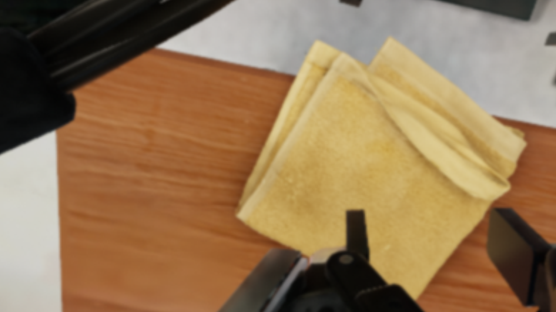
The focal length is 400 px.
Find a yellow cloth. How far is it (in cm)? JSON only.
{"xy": [417, 175], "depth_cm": 31.8}
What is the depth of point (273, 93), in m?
0.321
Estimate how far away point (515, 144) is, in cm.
30.5
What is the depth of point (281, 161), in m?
0.322
